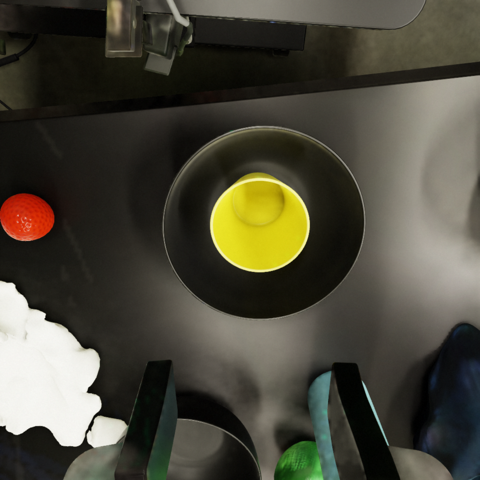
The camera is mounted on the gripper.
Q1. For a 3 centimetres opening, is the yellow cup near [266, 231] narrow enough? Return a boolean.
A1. False

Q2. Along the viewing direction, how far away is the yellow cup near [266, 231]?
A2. 39.7 centimetres

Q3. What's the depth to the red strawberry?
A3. 37.5 centimetres

